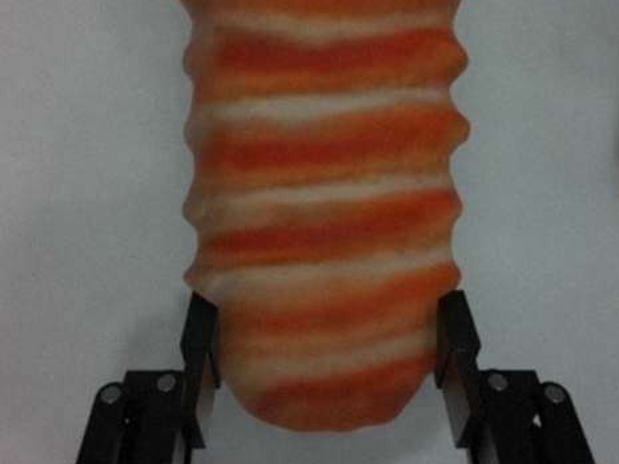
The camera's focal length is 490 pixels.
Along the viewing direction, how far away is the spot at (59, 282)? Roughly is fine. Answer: 6 inches
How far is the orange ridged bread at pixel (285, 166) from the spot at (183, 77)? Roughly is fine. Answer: 3 inches
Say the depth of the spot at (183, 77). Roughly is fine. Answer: 6 inches
